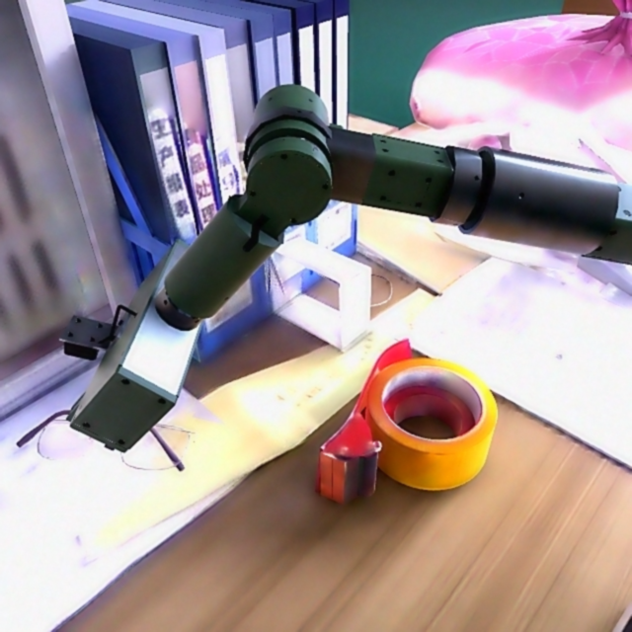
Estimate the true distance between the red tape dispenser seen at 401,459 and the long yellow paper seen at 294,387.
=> 15 centimeters
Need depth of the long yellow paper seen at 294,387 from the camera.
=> 59 centimeters
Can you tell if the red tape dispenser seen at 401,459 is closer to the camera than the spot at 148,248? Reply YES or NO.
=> YES
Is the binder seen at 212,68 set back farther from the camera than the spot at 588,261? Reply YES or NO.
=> NO
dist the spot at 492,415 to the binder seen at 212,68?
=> 38 centimeters
